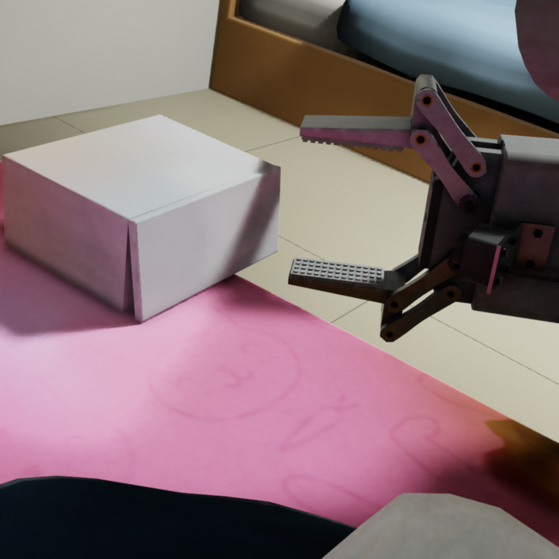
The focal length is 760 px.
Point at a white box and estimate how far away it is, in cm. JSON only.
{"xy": [138, 220], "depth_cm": 33.2}
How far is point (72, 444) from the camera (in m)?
0.282
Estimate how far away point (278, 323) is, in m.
0.375
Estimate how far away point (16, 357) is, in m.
0.319
